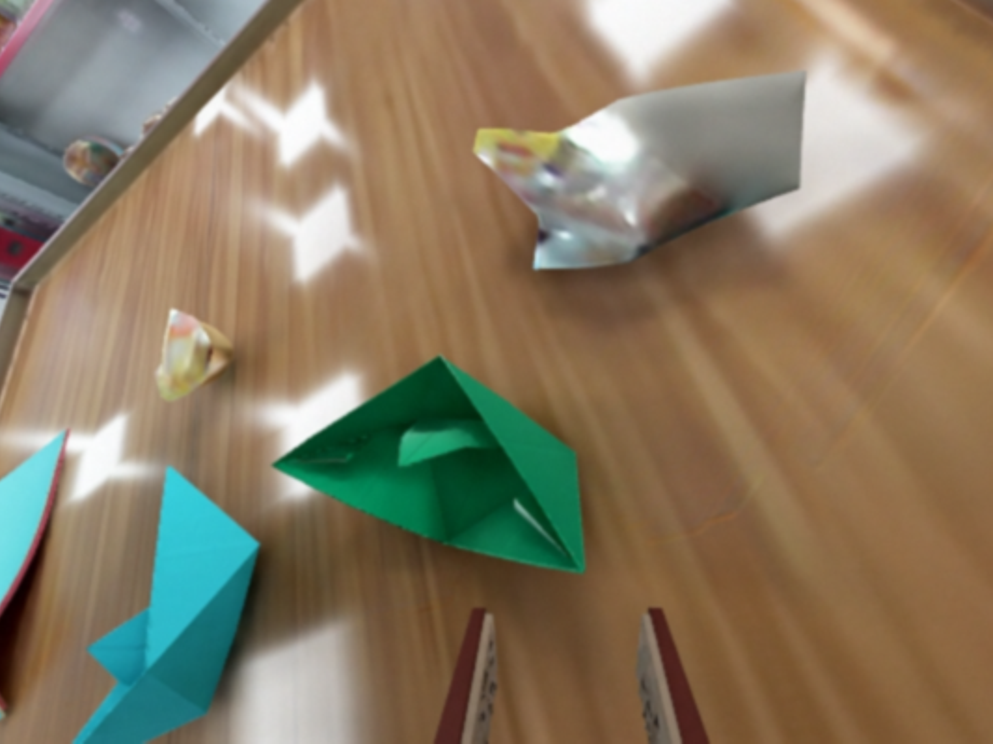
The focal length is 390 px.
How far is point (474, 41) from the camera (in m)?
0.34
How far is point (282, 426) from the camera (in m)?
0.31
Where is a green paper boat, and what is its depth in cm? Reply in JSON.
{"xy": [470, 457], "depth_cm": 22.4}
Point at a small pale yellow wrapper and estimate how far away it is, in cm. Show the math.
Position in the image: (190, 366)
Opposite edges: (186, 392), (204, 322)
Size in the image = √((204 - 186)² + (392 - 322)²) = 72 px
Physical size ≈ 6.2 cm
Distance from the camera = focal length × physical size / size in the image = 390 × 6.2 / 72 = 33.6 cm
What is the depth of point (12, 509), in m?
0.50
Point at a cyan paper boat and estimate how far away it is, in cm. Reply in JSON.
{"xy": [192, 612], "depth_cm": 23.5}
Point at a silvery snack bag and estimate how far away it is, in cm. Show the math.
Position in the image: (654, 191)
Opposite edges: (525, 202), (802, 142)
Size in the image = √((802 - 525)² + (202 - 142)²) = 283 px
Physical size ≈ 12.5 cm
Distance from the camera = focal length × physical size / size in the image = 390 × 12.5 / 283 = 17.2 cm
